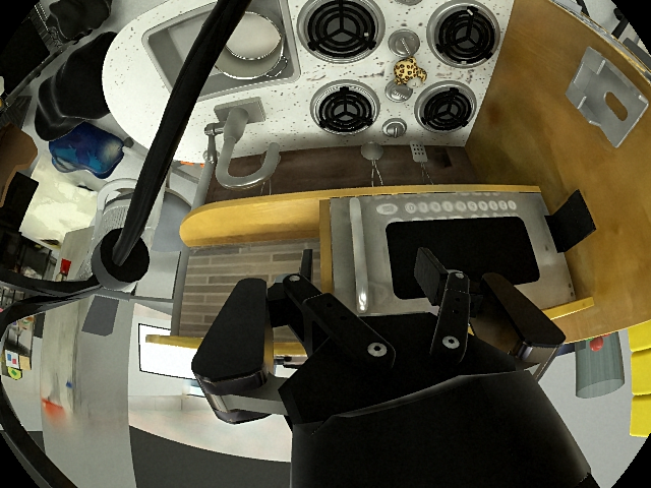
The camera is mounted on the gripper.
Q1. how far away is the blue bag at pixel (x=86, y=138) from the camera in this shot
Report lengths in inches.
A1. 32.2 inches

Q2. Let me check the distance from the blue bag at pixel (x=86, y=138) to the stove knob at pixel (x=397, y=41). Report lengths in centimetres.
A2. 140.5 centimetres

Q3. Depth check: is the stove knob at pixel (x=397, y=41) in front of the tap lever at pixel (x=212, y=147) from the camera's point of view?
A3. yes

